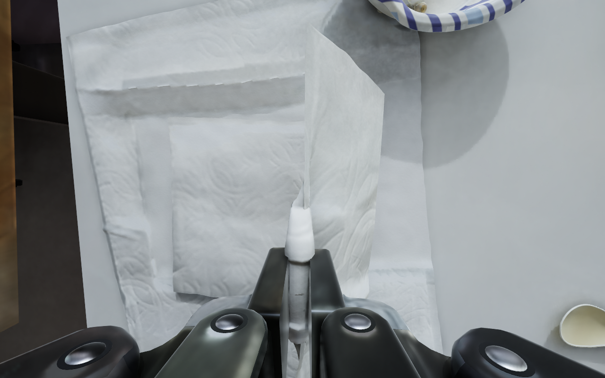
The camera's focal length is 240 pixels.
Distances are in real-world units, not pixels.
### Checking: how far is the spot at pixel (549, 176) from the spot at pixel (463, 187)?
about 6.7 cm

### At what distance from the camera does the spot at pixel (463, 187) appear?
about 20.0 cm

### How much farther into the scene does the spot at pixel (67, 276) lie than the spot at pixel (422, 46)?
about 86.5 cm

